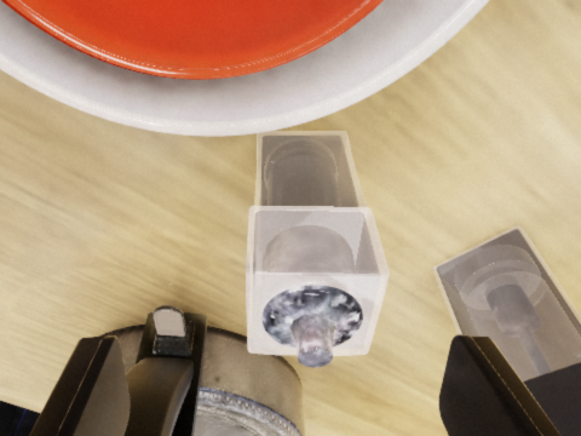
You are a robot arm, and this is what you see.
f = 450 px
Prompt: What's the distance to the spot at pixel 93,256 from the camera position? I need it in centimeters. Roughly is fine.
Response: 22

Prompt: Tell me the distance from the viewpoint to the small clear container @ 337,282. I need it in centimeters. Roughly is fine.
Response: 12

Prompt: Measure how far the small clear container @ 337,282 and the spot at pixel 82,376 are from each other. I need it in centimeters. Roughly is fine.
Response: 6

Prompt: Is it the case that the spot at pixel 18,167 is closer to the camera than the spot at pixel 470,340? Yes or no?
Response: no

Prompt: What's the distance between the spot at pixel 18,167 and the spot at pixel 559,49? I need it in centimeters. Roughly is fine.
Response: 21

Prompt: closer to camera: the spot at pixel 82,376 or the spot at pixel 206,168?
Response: spot at pixel 82,376

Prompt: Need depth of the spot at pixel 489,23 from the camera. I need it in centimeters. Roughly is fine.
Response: 15

